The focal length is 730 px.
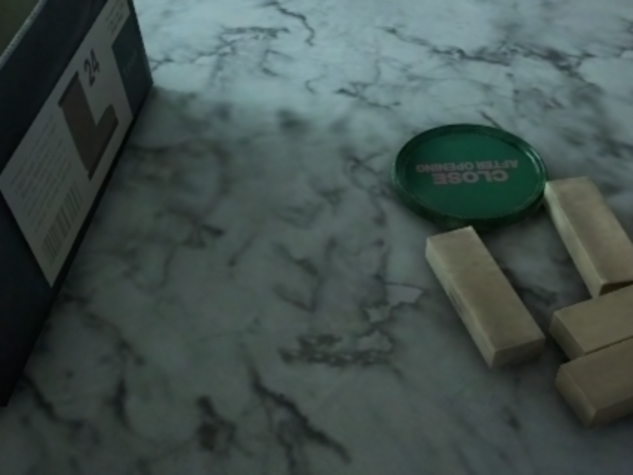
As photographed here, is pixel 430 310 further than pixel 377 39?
No

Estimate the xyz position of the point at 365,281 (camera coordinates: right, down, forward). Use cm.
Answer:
(2.5, 2.2, 37.3)

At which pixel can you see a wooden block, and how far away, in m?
[497,299], 0.342 m

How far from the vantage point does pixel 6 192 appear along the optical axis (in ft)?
1.03

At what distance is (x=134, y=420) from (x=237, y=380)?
4.9cm

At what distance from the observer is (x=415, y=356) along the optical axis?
0.34 m

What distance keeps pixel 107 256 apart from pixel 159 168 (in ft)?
0.25

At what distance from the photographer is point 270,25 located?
56.0cm

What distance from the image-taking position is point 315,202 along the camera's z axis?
0.42m

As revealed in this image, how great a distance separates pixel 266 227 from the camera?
0.40 meters

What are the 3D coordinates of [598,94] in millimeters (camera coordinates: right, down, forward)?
(182, -92, 477)

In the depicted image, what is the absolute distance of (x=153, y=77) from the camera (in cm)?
51.7

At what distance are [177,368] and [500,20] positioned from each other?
0.37 m

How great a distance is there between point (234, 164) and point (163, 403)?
16.8 cm

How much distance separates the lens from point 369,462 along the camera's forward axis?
0.30 m

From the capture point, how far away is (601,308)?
13.22 inches

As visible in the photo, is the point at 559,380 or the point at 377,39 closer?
the point at 559,380

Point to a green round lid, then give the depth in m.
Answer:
(435,172), 0.423 m

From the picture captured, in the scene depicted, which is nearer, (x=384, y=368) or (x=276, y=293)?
(x=384, y=368)
